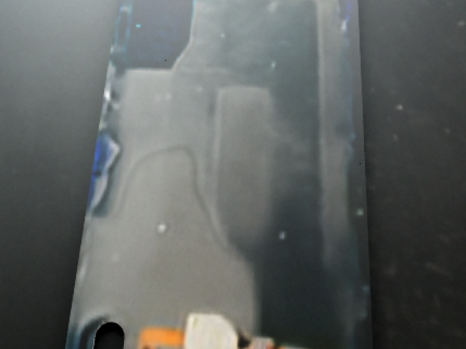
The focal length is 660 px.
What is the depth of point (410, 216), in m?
0.164
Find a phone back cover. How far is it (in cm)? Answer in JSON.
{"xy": [192, 161], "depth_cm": 17.3}
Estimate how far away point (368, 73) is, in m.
0.184
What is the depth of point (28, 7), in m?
0.202
